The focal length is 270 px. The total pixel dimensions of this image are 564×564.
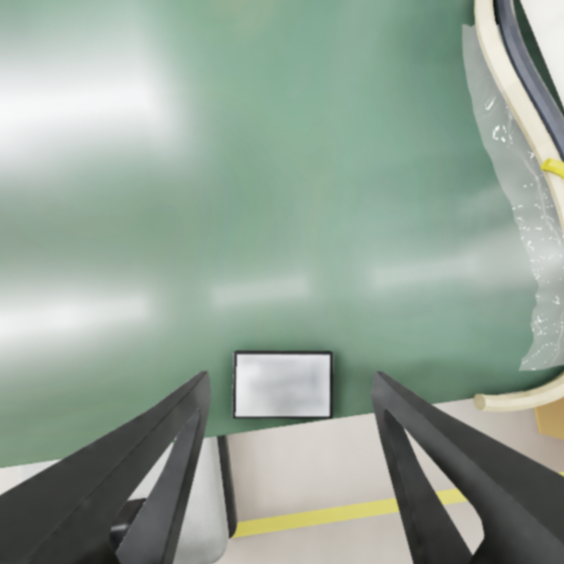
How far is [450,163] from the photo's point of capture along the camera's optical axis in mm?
152

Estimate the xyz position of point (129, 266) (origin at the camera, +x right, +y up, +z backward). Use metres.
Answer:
(-0.081, 0.007, -0.148)

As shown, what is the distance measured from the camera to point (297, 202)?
15.0 cm

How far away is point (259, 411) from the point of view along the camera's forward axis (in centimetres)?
13.2

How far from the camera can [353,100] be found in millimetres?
157

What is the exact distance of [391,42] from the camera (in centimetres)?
16.0

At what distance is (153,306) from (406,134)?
16.8 centimetres

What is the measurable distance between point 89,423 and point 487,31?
0.976 feet

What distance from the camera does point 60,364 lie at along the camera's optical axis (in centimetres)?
14.2

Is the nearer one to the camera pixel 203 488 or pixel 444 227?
pixel 444 227

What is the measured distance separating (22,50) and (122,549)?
0.241m

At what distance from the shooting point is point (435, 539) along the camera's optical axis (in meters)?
0.072

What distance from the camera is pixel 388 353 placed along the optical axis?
0.460 ft

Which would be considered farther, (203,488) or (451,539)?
(203,488)

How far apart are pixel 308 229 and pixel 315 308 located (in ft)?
0.142

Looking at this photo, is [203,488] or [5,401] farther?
[203,488]

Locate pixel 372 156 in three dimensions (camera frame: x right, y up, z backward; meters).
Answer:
(0.051, 0.069, -0.153)

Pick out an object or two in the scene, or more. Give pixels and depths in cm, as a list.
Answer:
- small rectangular block [273, 390]: 13.3 cm
